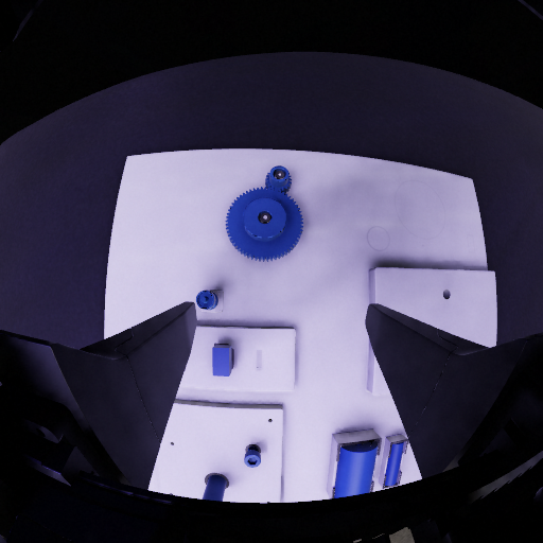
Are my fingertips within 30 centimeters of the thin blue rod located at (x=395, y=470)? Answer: yep
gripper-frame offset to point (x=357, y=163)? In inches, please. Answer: Move 3 inches to the right, 3 inches up and 6 inches forward.
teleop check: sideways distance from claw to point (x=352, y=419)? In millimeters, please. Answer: Best guess: 67 millimeters to the right.
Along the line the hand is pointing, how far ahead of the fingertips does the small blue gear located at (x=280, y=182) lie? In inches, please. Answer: Around 5 inches forward.
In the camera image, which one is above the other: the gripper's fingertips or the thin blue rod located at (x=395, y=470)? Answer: The gripper's fingertips appear above the thin blue rod located at (x=395, y=470) in the camera image.
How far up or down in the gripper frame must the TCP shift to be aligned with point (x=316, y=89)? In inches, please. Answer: The up/down move of the end effector in its own frame that lines it up with point (x=316, y=89) is 6 inches up.
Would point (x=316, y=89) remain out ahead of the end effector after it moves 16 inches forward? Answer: nope
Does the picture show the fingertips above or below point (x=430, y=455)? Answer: In the picture, the fingertips are above point (x=430, y=455).
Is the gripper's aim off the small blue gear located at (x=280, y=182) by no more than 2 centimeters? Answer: nope
